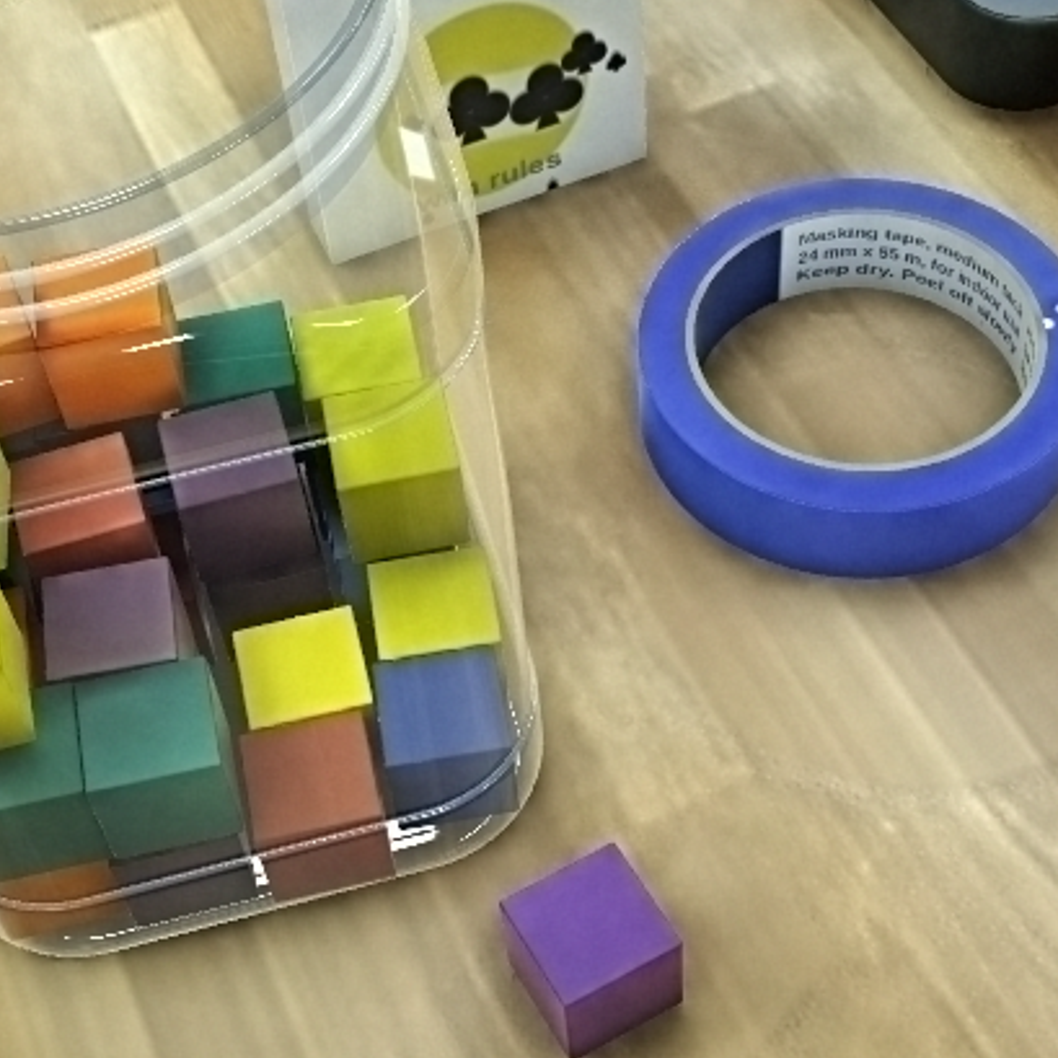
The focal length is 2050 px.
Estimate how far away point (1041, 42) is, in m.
0.514
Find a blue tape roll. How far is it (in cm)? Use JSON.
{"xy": [671, 347], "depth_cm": 46.4}
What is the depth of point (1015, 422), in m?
0.443
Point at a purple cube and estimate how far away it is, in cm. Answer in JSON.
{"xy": [562, 927], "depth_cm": 38.0}
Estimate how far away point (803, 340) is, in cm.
49.6
